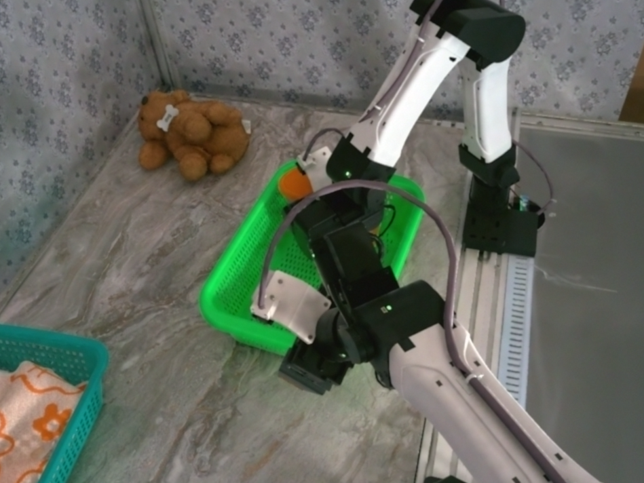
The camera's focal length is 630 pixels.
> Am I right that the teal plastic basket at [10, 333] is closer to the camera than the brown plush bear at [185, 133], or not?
Yes
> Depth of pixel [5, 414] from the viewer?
79.0 centimetres
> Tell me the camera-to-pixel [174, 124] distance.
120.1 centimetres
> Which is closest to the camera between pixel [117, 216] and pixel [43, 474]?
Pixel [43, 474]
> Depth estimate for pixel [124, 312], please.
102.6 centimetres
